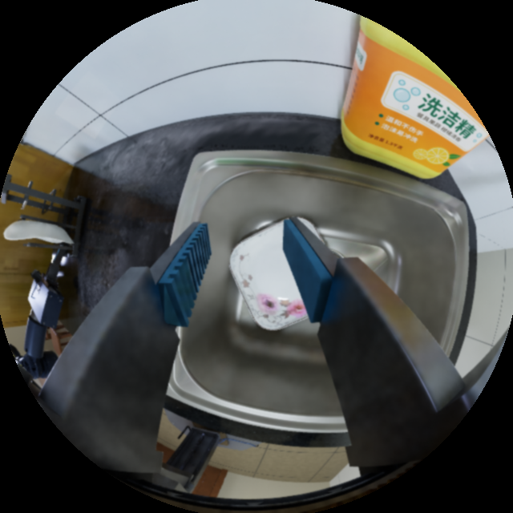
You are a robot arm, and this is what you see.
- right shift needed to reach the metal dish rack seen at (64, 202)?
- no
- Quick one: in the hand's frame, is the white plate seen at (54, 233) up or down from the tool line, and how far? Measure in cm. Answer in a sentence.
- The up/down move of the end effector in its own frame that lines it up with the white plate seen at (54, 233) is 1.8cm down.
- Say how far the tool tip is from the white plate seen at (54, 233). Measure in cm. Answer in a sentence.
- The straight-line distance between the gripper tips and the white plate seen at (54, 233) is 39.1cm.
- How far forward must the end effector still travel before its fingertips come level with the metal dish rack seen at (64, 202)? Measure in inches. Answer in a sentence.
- The fingertips would come level with the metal dish rack seen at (64, 202) after a forward move of 7.1in.
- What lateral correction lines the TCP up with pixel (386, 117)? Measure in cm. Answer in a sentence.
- The lateral offset of pixel (386, 117) from the gripper fingertips is 11.9cm right.
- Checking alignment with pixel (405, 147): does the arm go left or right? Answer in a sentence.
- Relative to the gripper, pixel (405, 147) is on the right.
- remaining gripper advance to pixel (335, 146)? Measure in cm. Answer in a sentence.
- Counting only the direction the gripper points, pixel (335, 146) is ahead of the jaw tips by 14.4cm.
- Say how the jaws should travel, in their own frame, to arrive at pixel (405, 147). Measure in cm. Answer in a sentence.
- Using the gripper's own axes, the move from the fingertips to pixel (405, 147) is 15.7cm right, 7.5cm up and 6.3cm forward.
